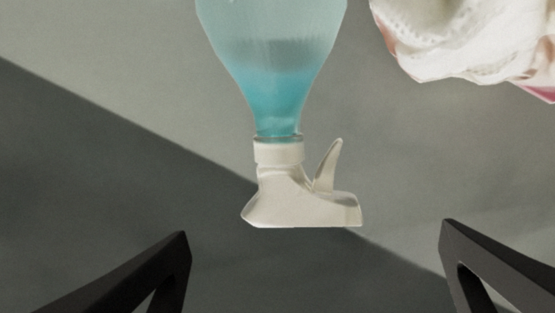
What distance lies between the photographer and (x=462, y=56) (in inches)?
9.91

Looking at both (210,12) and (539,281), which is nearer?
(539,281)

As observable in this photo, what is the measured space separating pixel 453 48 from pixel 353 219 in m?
0.139

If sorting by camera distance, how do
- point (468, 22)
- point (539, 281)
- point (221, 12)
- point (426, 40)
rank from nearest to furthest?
point (539, 281), point (221, 12), point (468, 22), point (426, 40)

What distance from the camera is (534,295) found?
0.065m

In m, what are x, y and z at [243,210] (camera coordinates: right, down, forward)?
(-0.023, 0.037, 0.227)

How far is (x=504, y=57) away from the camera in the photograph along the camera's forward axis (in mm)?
240

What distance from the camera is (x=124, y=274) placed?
0.085 meters

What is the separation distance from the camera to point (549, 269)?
68 mm

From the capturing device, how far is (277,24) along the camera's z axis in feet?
0.597

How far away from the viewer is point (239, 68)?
0.200m

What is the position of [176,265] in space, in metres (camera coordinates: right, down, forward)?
(-0.033, 0.035, 0.110)

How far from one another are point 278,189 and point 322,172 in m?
0.031

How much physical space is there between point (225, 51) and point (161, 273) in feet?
0.455

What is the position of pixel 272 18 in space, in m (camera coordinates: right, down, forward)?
(-0.002, -0.076, 0.181)

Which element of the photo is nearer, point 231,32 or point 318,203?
point 231,32

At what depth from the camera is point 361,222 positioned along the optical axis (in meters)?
0.218

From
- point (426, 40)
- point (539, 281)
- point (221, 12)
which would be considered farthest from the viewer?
point (426, 40)

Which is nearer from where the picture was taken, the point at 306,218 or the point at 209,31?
the point at 209,31

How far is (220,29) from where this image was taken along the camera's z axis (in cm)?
19.3

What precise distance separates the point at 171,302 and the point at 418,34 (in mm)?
240

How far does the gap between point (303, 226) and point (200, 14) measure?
0.487 ft

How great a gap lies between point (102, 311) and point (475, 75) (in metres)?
0.310
